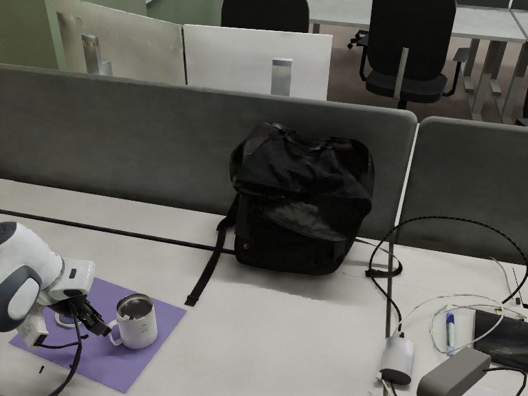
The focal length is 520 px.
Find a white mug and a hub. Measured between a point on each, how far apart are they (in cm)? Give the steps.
White mug: pixel (146, 327), depth ≈ 116.9 cm
Hub: pixel (392, 355), depth ≈ 115.1 cm
Difference across the image ≈ 55.5 cm
Depth difference = 116.9 - 115.1 = 1.8 cm
Straight-line distance = sqrt(difference across the image^2 + depth difference^2) = sqrt(55.5^2 + 1.8^2) = 55.5 cm
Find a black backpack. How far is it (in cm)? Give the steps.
Pixel: (294, 229)
Opposite edges: (269, 122), (291, 272)
Span in the image = sqrt((291 - 269)^2 + (272 - 122)^2) = 152 px
Actual span ≈ 40.7 cm
Depth = focal length * actual span / span in the image = 520 * 40.7 / 152 = 139.2 cm
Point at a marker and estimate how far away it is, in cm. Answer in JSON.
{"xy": [450, 333], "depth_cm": 124.1}
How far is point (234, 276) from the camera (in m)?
1.412
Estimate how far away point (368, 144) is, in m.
1.430
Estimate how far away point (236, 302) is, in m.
1.332
